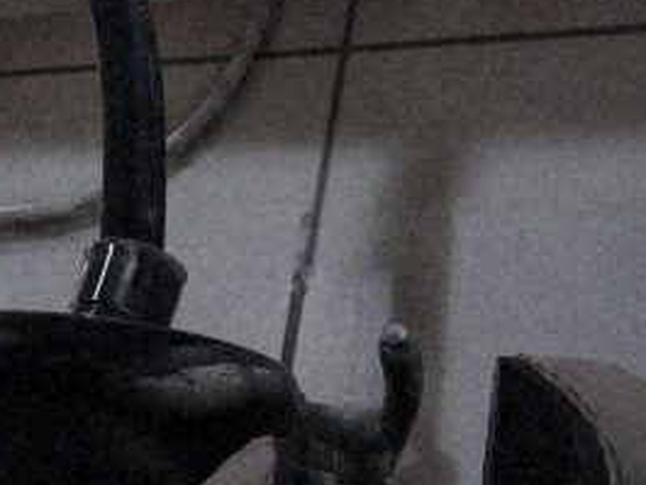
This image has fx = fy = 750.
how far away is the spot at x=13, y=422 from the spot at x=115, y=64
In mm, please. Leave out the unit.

102

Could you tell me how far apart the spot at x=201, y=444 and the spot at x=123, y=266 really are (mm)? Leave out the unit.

53

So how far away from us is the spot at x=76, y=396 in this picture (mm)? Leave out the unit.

151

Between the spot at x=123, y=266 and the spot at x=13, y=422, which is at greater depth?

spot at x=123, y=266

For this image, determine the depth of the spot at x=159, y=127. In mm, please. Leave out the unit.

210

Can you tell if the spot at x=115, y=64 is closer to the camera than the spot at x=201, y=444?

nope

